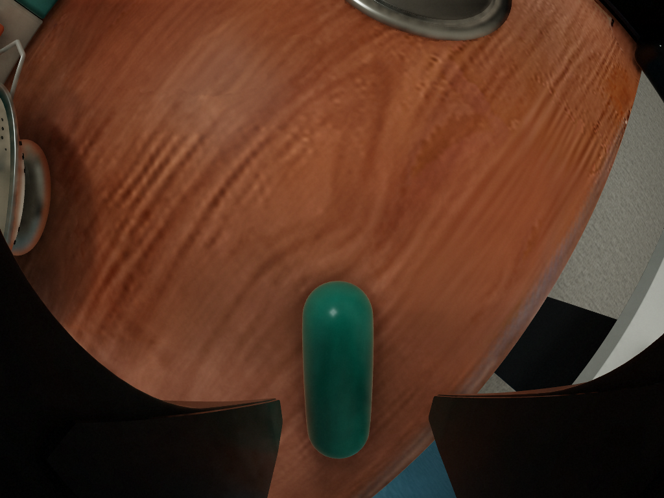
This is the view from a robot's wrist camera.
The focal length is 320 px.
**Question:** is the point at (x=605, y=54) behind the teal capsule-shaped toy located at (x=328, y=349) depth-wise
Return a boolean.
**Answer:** True

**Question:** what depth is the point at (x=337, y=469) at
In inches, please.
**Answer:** 5.2 in

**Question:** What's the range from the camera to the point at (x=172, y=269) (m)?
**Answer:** 0.122 m

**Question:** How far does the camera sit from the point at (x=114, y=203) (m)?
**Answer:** 0.119 m

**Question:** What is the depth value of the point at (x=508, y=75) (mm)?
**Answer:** 121 mm

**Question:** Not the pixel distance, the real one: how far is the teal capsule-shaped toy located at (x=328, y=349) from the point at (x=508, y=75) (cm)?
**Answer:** 14.2 cm

